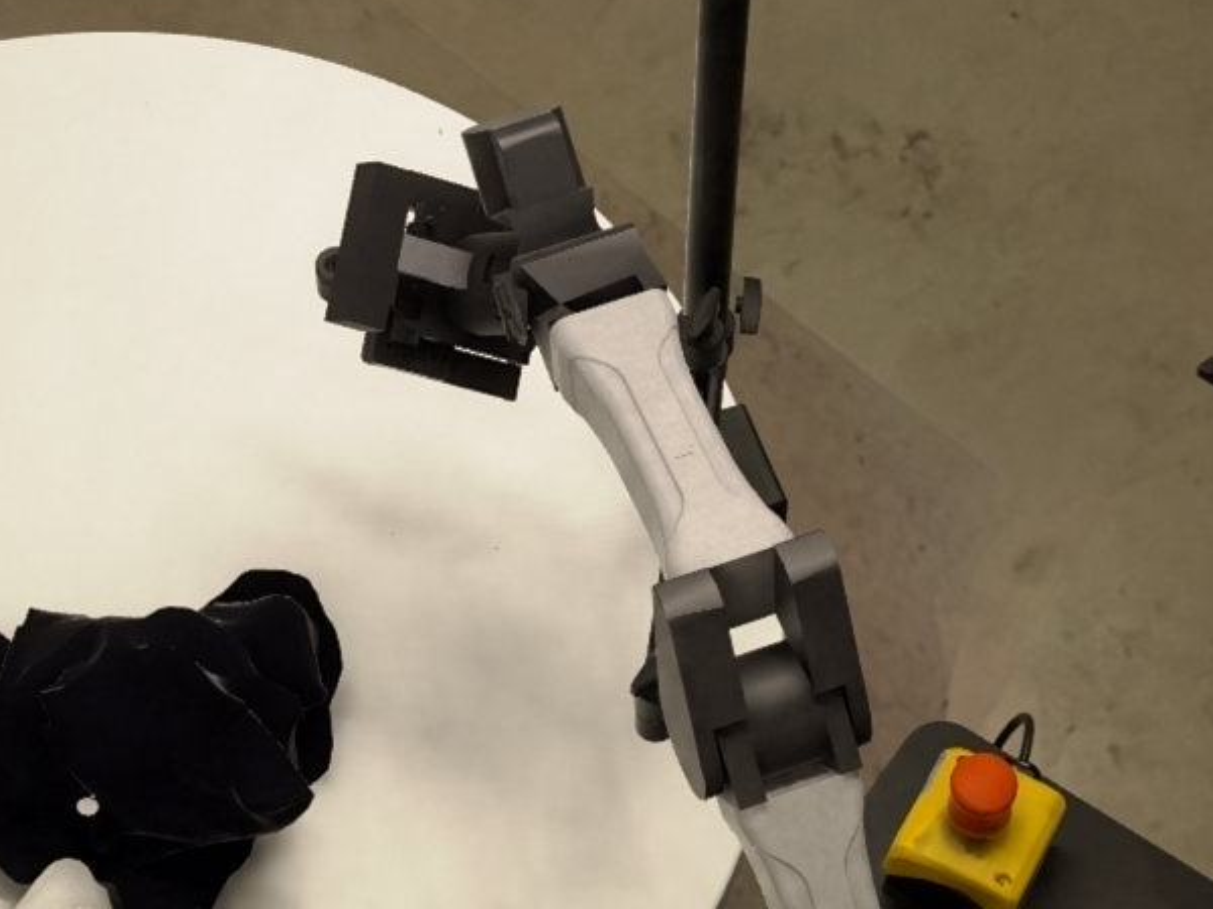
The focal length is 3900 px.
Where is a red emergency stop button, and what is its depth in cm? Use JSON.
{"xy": [995, 780], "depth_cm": 215.0}
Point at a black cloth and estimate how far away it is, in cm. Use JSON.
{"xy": [170, 736], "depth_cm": 225.9}
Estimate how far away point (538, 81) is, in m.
3.543
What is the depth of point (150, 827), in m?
2.302
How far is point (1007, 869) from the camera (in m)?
2.167
